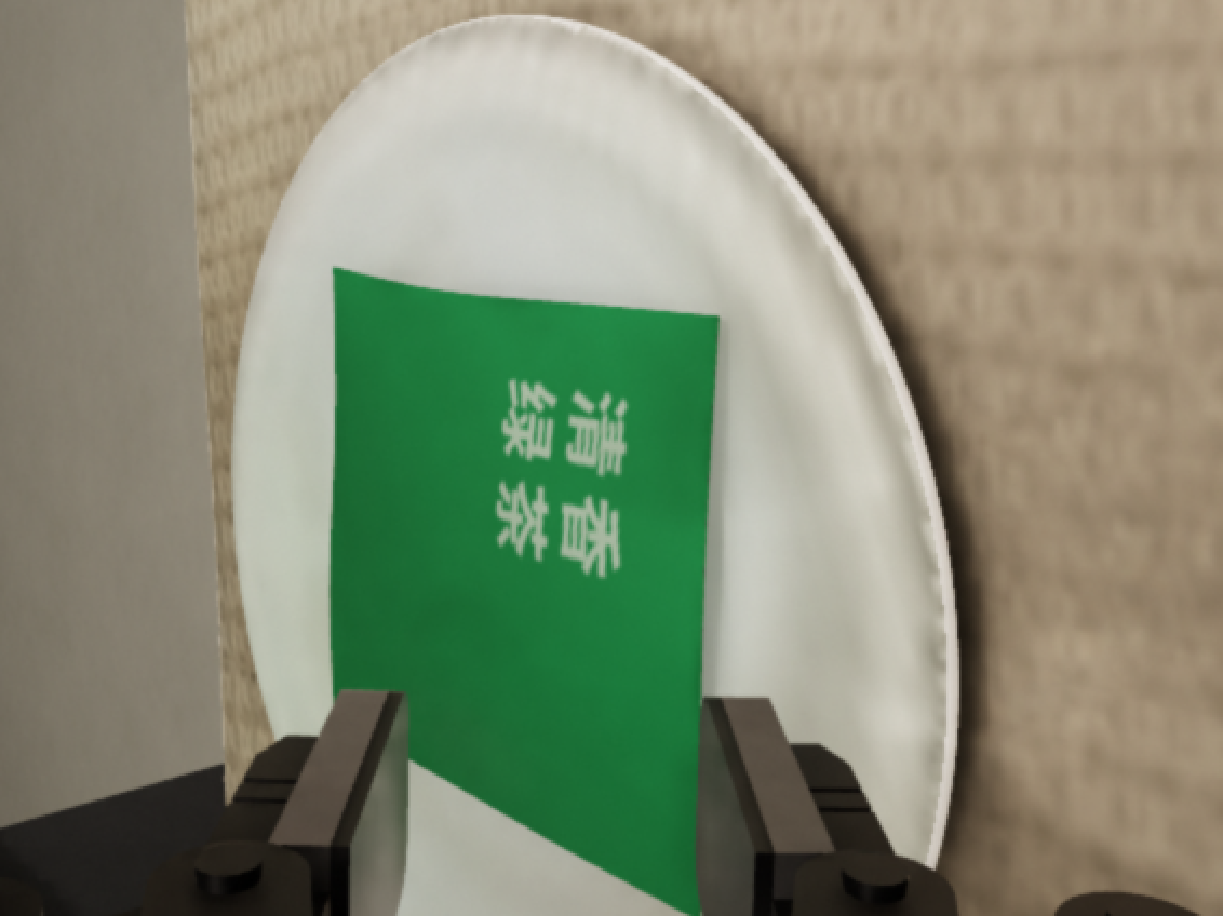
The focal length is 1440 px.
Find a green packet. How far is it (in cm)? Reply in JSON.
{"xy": [508, 504], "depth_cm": 21.9}
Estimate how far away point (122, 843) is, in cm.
53.9
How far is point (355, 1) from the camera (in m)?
0.262
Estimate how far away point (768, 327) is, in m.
0.182
